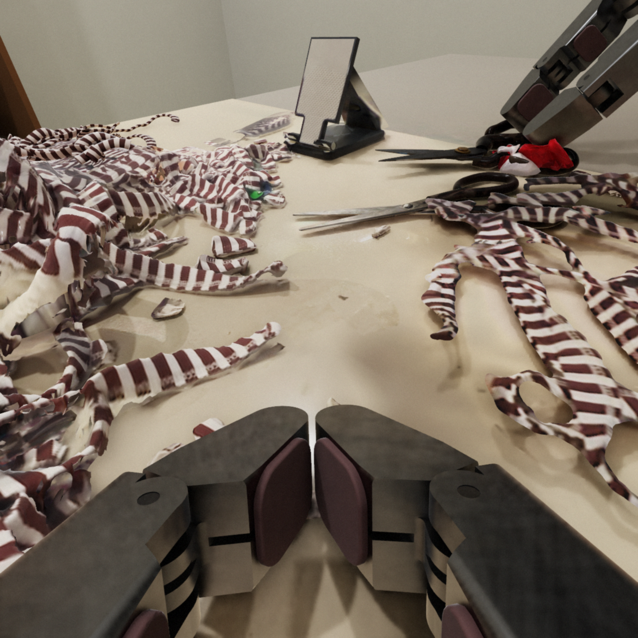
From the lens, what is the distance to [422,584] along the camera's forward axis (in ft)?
0.34

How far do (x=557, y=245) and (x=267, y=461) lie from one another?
0.785 ft

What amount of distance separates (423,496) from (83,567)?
0.243 ft

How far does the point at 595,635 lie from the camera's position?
0.190ft

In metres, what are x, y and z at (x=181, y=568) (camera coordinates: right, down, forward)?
(-0.032, 0.057, 0.091)

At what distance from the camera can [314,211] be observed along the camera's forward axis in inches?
13.31

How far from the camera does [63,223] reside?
19.0 centimetres

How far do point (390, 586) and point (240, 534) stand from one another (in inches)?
1.65

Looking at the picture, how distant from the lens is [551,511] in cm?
8.4

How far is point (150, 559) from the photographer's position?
0.07 m

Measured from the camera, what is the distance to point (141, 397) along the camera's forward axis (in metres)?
0.19

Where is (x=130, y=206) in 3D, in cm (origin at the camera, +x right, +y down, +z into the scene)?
(-13.9, -8.3, 29.3)

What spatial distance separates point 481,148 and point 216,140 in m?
0.33

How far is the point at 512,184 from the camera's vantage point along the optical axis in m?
0.36

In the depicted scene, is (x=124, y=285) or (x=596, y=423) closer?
(x=596, y=423)

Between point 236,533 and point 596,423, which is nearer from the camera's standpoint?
point 236,533

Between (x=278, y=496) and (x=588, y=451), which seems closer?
(x=278, y=496)
